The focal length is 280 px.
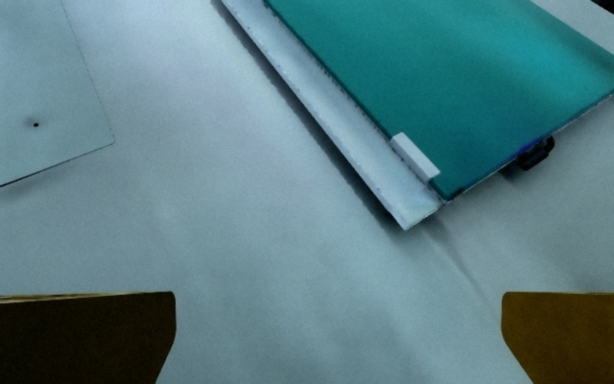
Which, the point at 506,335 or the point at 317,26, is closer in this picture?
the point at 506,335

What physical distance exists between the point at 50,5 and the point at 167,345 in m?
0.367

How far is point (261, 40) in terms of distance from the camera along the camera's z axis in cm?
23.6

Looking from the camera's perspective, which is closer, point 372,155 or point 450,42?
point 372,155

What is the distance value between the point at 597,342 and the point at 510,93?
0.713 feet

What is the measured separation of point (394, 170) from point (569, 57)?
208mm

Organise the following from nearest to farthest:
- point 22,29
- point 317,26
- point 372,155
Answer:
point 372,155
point 317,26
point 22,29

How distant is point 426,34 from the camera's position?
245mm

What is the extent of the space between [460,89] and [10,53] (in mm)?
377

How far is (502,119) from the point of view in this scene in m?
0.204

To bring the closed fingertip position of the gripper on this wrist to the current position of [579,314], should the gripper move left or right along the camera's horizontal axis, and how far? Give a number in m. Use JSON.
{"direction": "right", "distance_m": 0.048}

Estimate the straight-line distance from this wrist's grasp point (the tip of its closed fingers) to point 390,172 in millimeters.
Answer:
120

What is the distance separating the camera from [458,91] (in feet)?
0.703

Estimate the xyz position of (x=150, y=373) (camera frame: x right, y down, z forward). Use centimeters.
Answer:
(-3.9, 4.5, 7.0)

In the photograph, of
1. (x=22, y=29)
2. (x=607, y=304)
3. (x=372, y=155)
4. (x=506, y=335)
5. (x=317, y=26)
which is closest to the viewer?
(x=607, y=304)

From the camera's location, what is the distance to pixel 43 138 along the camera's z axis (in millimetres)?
208

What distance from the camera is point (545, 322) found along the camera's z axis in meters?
0.069

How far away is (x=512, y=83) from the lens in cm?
22.4

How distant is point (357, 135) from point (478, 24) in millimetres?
177

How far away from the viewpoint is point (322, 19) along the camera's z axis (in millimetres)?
243

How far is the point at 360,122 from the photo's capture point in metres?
0.203

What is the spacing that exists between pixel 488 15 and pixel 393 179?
212mm

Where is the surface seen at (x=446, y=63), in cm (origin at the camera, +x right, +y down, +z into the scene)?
(11.3, -10.3, 22.8)

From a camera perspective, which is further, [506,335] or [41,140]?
[41,140]

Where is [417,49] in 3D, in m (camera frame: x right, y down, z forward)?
(0.092, -0.118, 0.234)

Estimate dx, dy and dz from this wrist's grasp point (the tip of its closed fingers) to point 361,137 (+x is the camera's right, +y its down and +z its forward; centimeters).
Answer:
(2.8, -7.2, 11.2)

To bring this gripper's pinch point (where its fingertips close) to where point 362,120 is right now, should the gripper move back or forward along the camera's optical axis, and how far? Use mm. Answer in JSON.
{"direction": "forward", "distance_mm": 120}
